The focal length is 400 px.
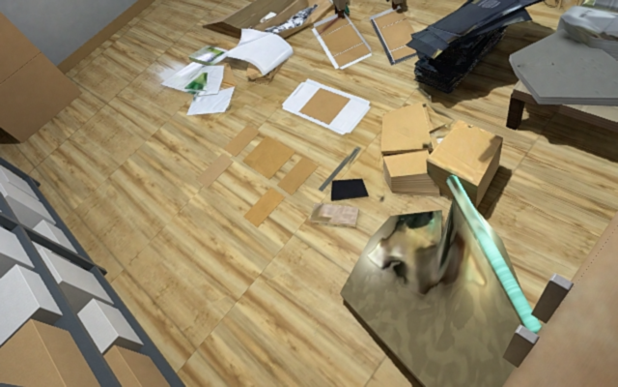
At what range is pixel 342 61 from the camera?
225.6 centimetres

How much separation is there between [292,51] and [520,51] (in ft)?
4.183

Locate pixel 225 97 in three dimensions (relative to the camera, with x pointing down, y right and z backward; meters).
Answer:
(-0.569, -0.494, -2.386)

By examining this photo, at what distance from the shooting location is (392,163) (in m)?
1.678

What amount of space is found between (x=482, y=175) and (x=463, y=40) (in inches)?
23.45

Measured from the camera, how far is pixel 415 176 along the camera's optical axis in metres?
1.625

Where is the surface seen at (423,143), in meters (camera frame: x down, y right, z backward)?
(-0.217, 0.499, -1.758)

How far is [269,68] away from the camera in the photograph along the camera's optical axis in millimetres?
2330

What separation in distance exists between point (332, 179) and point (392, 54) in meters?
0.827

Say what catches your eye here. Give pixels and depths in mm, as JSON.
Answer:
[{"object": "black rectangular slab", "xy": [341, 192], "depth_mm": 1778}, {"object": "white sheet", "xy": [342, 104], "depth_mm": 2076}, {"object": "brown board", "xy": [260, 214], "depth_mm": 1858}]

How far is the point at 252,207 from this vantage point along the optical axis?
6.207 ft

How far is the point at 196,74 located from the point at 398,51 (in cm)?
127.0

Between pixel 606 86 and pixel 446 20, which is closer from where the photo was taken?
pixel 606 86

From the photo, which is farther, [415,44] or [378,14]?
[378,14]

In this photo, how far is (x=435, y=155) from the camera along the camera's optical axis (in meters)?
1.535

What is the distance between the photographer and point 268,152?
2049 millimetres

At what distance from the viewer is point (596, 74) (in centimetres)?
142.2

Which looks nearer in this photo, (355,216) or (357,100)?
(355,216)
